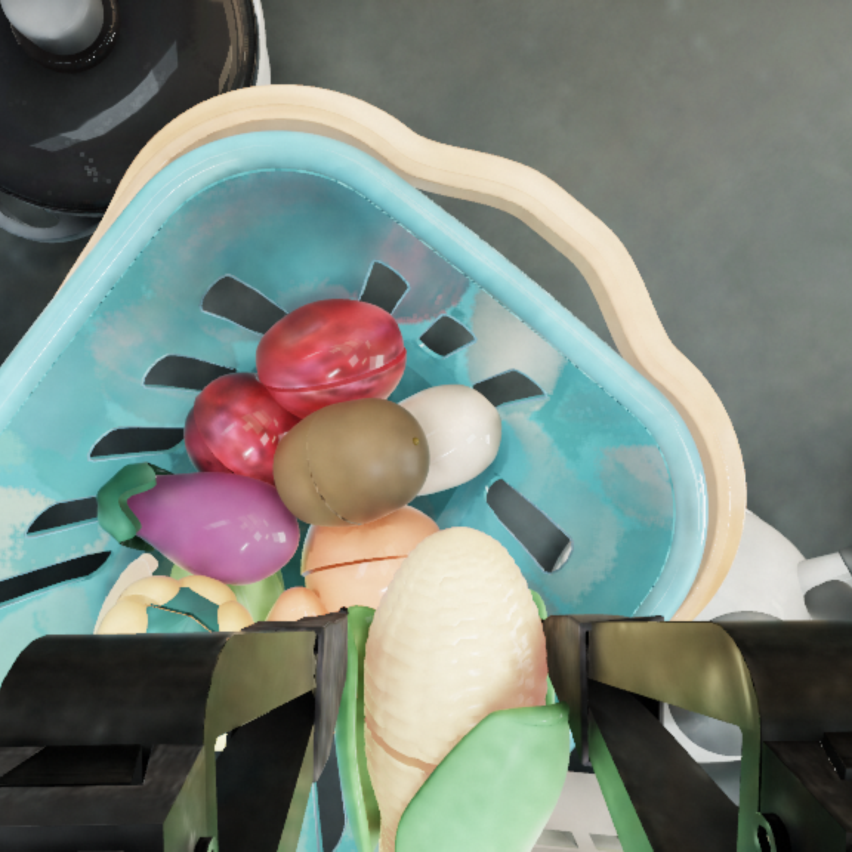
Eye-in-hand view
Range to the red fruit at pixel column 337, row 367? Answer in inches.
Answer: Close to 9.3 in.
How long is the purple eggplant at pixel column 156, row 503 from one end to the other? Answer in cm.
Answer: I'd guess 7.5 cm.
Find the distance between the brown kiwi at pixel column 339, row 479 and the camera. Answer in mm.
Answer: 220 mm from the camera.
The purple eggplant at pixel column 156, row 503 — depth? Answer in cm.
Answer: It's roughly 23.7 cm from the lens.
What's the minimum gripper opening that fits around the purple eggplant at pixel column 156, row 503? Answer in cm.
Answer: Probably around 3.6 cm.
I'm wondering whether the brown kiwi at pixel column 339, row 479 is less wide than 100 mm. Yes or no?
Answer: Yes.
